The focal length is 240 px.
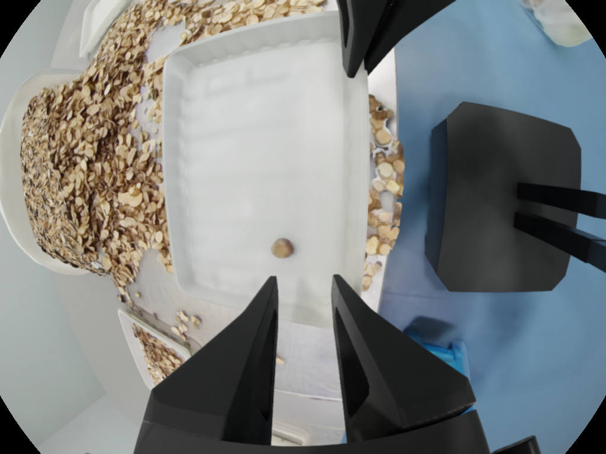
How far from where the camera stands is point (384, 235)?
20.5 centimetres

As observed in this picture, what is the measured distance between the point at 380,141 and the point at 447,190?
1.823ft

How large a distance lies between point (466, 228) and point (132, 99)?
859mm

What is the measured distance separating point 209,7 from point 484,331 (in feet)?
4.844

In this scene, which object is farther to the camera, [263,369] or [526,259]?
[526,259]

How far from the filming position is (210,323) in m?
0.301

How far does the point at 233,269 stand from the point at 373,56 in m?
0.151

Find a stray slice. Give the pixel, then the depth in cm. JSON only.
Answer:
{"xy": [280, 250], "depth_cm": 14.0}

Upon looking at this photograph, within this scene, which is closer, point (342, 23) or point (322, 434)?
point (342, 23)

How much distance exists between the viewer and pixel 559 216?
1.582ft

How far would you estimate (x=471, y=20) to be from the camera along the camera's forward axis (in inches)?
23.33

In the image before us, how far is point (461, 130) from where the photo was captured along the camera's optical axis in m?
0.558

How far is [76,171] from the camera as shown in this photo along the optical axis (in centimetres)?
26.7

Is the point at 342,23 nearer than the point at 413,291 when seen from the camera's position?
Yes

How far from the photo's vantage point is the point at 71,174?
0.262m

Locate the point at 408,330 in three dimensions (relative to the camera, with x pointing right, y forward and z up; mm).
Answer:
(496, 975, -488)

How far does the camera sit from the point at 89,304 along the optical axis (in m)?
0.475

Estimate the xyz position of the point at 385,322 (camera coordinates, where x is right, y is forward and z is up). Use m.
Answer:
(0.025, 0.064, -0.028)
